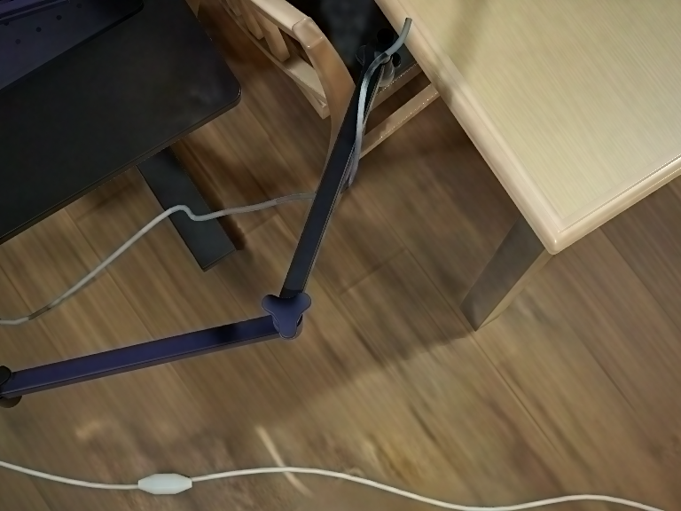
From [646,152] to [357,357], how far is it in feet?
2.745

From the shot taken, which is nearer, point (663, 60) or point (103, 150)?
point (103, 150)

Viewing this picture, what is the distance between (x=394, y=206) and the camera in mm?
2165

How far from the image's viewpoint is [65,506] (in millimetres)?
2040

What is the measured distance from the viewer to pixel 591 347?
2.117 meters

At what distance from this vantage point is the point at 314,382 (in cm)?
209.4

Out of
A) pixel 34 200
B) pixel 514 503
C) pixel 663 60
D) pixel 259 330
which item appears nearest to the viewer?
pixel 259 330

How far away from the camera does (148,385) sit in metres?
2.087

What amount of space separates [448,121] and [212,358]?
1.983 ft

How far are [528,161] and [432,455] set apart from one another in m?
0.821

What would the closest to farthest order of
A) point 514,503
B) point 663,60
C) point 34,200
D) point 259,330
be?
point 259,330 < point 34,200 < point 663,60 < point 514,503

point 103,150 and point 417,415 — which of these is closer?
point 103,150

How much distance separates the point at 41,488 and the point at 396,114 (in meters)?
0.871

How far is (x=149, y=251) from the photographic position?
213.8cm

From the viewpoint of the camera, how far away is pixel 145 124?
1296mm

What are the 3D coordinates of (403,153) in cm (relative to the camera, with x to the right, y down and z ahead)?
(11.3, -18.4, 218.7)

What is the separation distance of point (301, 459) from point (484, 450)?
314 mm

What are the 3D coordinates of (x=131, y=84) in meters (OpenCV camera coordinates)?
(-0.226, -0.185, 1.305)

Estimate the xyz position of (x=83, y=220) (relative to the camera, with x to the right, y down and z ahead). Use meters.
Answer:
(-0.457, -0.062, 2.148)

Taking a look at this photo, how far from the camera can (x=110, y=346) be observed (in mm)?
2100

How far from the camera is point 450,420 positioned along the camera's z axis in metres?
2.085

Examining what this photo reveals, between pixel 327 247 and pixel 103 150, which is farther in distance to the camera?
pixel 327 247

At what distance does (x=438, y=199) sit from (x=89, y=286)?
2.098ft
